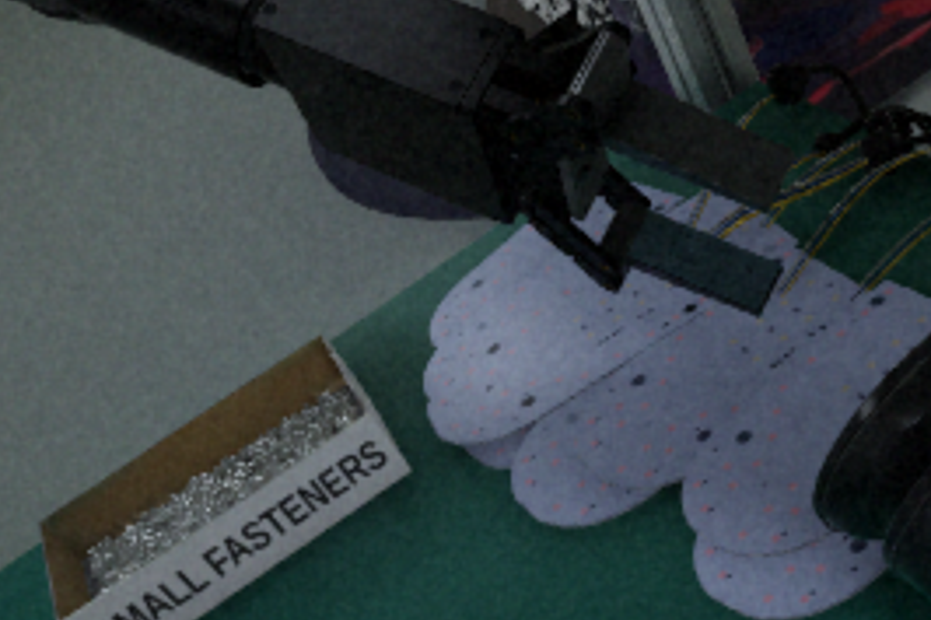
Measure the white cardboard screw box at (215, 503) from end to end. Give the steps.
Real span ≈ 19.0 cm
Endpoints: (56, 613), (366, 399)
Span in the image = √((366 − 56)² + (613 − 399)²) = 377 px
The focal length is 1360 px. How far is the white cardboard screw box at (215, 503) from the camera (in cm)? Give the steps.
Depth = focal length × real span / span in the image = 1360 × 19.0 / 377 = 68.5 cm
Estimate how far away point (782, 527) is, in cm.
55.3
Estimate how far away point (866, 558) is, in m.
0.53
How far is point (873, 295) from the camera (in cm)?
63.1
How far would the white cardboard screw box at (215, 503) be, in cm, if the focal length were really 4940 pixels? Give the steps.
Depth = focal length × real span / span in the image = 4940 × 19.0 / 377 = 249.0 cm
